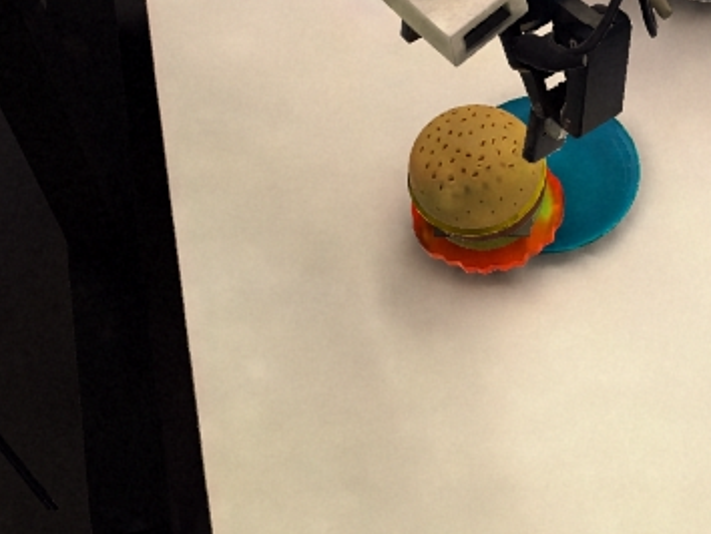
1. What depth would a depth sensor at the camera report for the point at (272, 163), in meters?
1.048 meters
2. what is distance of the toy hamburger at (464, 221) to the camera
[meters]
0.953 meters
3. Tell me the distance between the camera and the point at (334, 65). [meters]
1.075 meters
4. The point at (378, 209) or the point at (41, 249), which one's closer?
The point at (378, 209)
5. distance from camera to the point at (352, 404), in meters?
0.971 meters
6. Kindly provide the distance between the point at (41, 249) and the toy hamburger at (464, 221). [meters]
1.065 meters
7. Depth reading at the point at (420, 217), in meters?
0.998 meters
